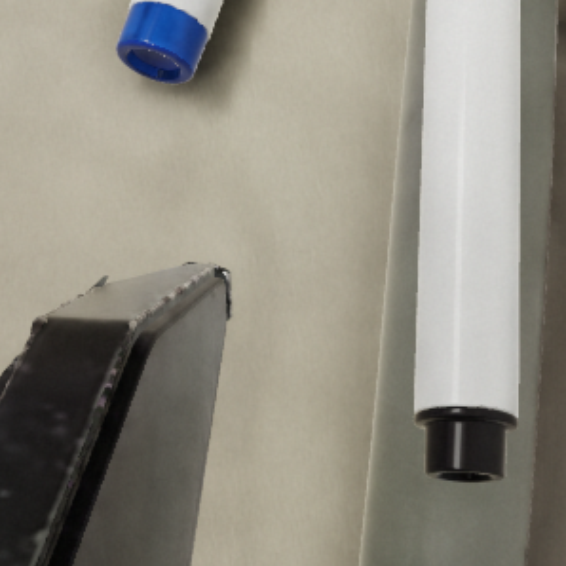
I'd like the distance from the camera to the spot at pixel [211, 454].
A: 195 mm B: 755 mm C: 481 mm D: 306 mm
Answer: A
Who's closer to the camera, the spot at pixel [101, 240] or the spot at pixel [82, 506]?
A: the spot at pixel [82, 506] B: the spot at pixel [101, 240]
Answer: A
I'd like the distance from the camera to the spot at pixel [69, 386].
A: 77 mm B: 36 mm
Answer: A
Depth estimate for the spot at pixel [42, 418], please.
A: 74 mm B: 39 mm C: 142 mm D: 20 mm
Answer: A
